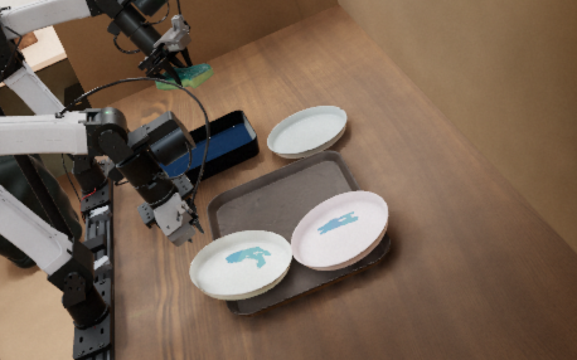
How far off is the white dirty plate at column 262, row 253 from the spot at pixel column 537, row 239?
~1.6 ft
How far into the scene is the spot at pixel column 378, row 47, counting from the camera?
~6.5 ft
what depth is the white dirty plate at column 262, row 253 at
~4.6 ft
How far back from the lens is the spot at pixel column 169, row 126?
~4.1 ft
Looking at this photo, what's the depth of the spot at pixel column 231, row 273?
~4.5 ft
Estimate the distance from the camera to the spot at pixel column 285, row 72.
~6.7 ft
